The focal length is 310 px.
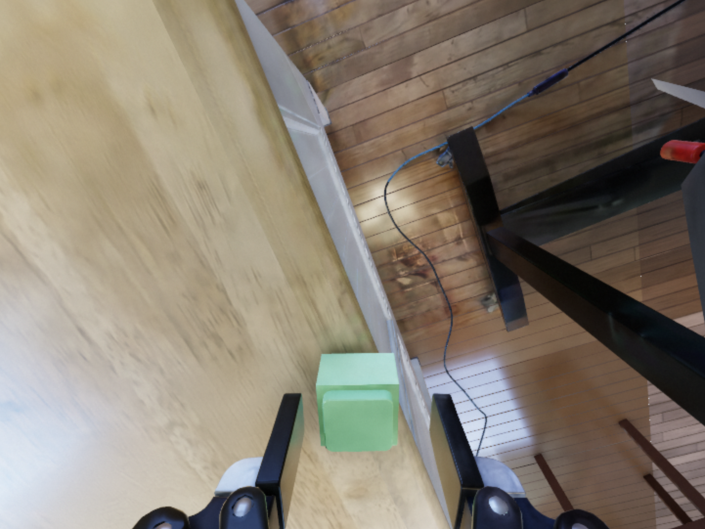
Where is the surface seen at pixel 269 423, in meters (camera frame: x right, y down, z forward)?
(-0.040, 0.076, 0.153)

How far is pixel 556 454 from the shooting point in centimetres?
138.9

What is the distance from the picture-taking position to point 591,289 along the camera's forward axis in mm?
508

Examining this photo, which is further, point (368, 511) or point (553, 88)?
point (553, 88)

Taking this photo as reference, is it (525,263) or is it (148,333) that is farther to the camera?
(525,263)

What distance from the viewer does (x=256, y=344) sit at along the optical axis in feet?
0.45

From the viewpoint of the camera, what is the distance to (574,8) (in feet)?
2.68

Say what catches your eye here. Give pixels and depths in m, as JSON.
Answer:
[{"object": "green block", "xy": [353, 385], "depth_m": 0.119}]

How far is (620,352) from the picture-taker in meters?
0.46

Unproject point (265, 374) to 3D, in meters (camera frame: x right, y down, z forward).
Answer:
(-0.039, 0.050, 0.143)

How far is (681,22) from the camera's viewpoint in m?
0.82

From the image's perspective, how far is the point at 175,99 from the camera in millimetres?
103

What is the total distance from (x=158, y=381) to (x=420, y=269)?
3.298ft

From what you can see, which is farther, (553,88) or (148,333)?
(553,88)

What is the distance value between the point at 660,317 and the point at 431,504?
0.43 metres

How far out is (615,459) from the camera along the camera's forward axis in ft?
4.57

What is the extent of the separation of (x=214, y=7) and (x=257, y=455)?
0.616 feet

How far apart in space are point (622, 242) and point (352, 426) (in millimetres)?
1312
